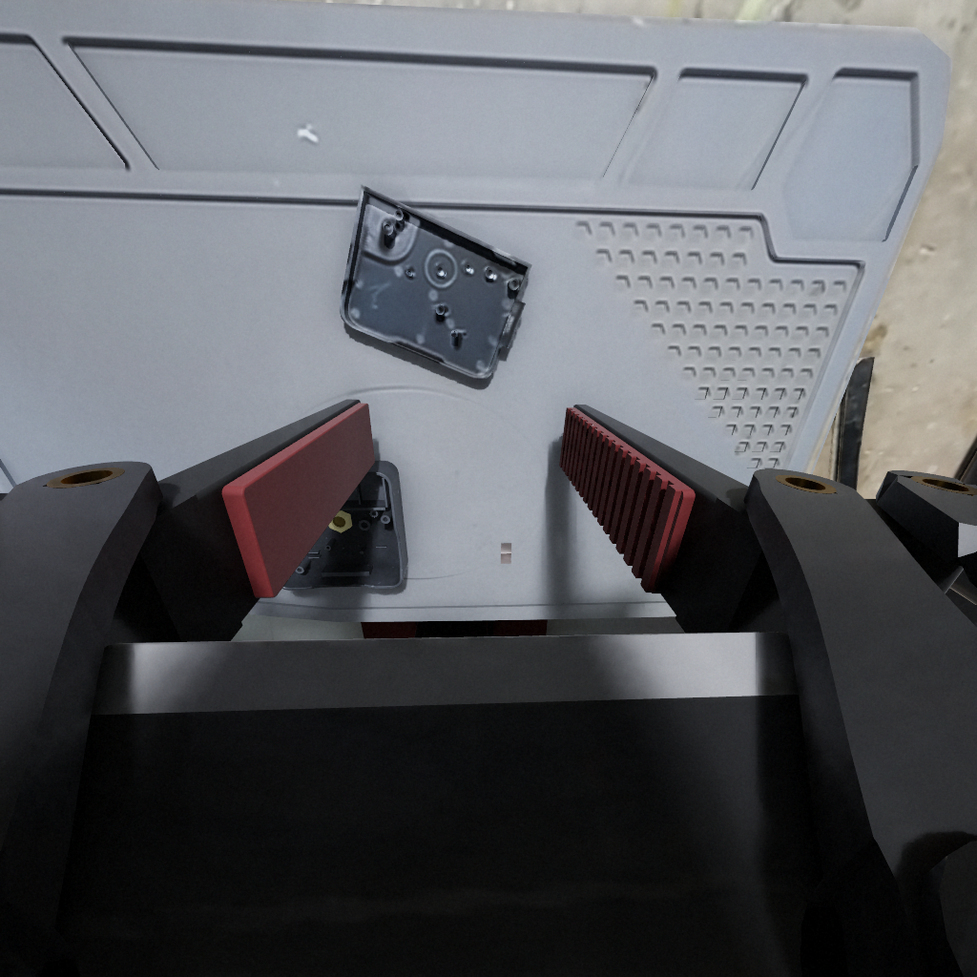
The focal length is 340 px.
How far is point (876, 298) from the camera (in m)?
0.126
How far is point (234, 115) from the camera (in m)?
0.101
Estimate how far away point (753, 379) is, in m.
0.138
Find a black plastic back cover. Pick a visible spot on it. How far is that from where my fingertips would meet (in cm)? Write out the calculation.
Where the fingertips would meet: at (468, 429), depth ≈ 12.4 cm
Black plastic back cover: at (431, 263), depth ≈ 11.6 cm
Forward = object depth - fingertip depth = 11.6 - 12.4 = -0.8 cm
Right of the fingertips ≈ -1.2 cm
Down from the fingertips ≈ -5.6 cm
Distance = √(forward² + right² + down²) = √((-0.8)² + (-1.2)² + (-5.6)²) = 5.8 cm
